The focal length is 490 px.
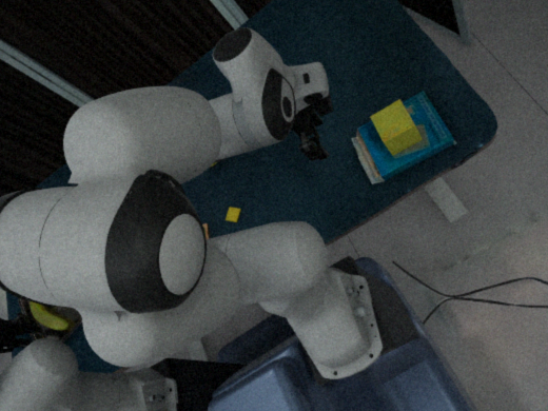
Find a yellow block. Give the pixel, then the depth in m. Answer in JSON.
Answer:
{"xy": [398, 129], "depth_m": 0.981}

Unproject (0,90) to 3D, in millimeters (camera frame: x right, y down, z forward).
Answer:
(-870, -367, 1577)

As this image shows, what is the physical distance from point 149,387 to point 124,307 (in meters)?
0.773

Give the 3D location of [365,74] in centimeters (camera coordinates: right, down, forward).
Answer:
(21.8, -31.4, 117.6)

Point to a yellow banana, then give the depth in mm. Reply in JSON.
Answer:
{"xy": [50, 320], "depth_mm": 1357}

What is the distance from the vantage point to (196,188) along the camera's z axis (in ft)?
4.297

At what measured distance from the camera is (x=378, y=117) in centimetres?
101.0

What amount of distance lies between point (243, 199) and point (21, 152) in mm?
995

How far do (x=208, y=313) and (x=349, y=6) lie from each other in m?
0.994

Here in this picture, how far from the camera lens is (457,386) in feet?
4.340

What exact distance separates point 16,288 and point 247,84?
16.80 inches

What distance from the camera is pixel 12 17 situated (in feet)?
4.728

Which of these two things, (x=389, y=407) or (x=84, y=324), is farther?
(x=389, y=407)

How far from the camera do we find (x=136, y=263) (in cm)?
37.2

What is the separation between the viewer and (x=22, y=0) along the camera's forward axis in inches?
55.66

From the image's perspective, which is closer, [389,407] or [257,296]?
[257,296]

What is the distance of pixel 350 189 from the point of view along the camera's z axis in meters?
1.098

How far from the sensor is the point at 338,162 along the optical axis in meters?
1.133

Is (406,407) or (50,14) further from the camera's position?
(50,14)
